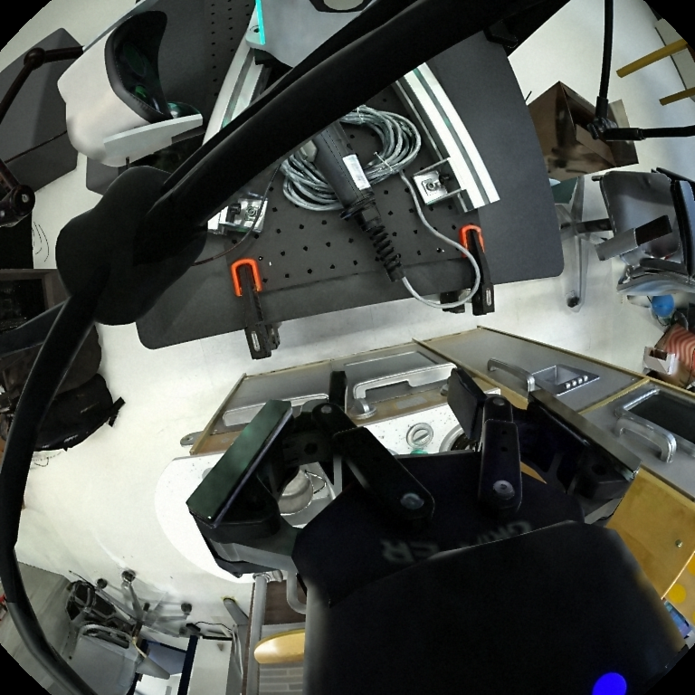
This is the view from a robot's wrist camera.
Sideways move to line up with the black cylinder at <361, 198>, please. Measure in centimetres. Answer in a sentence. To line the gripper up with the black cylinder at <361, 198>, it needs to move 1.1cm left.
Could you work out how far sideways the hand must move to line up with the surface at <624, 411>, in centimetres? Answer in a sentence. To line the gripper up with the surface at <624, 411>, it needs to move 38.9cm right.
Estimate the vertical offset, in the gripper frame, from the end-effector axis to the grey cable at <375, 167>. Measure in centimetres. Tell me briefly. The gripper should go 15.3cm up.
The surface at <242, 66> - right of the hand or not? Nope.
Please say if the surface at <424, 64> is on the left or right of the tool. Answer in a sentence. Relative to the end effector, the surface at <424, 64> falls on the right.
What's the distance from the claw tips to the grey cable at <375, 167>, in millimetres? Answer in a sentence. Right now, the grey cable at <375, 167> is 244mm from the gripper tips.
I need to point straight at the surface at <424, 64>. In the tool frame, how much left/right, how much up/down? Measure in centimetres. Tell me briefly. The gripper should go 6.7cm right and 30.2cm up.
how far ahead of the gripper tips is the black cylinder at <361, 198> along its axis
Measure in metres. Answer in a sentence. Ignoring sideways offset, the black cylinder at <361, 198> is ahead of the fingertips along the approach axis by 0.165m.
